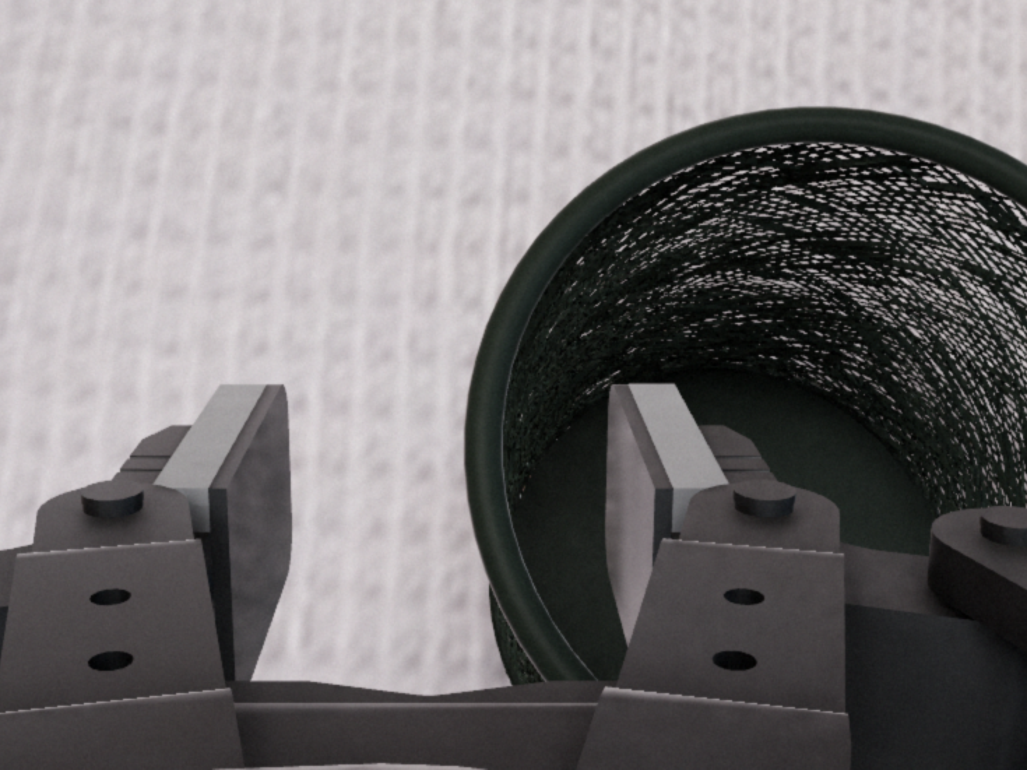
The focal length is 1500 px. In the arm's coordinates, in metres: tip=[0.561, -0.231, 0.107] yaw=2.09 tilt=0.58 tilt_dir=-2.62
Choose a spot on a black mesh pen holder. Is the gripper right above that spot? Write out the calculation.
Black mesh pen holder: pixel (524, 521)
Where the gripper would land: (461, 636)
Offset right in the picture ≈ 0.011 m
Offset up in the picture ≈ 0.019 m
Picture right, in the arm's axes = (cos(yaw), sin(yaw)) = (cos(2.09), sin(2.09)) = (-0.496, 0.868)
Picture up, in the arm's axes = (-sin(yaw), cos(yaw)) = (-0.868, -0.496)
Move = offset right × picture right + offset up × picture up = 0.011 × (-0.496, 0.868) + 0.019 × (-0.868, -0.496) = (-0.022, 0.000) m
Target = tip + move = (0.561, -0.231) + (-0.022, 0.000) = (0.539, -0.231) m
Length of the move = √((-0.022)² + 0.000²) = 0.022 m
Lined up (within 0.02 m)? 0.022 ≥ 0.02, so no
